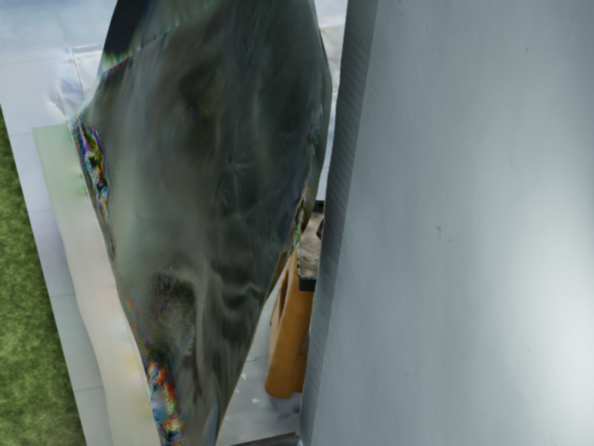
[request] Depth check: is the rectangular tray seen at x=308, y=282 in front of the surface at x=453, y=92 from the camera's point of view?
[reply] no
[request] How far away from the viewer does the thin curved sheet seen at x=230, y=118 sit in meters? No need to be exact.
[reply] 4.3 m
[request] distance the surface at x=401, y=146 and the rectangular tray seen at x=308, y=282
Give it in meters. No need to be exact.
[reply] 1.1 m
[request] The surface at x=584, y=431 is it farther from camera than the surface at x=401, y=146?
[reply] no
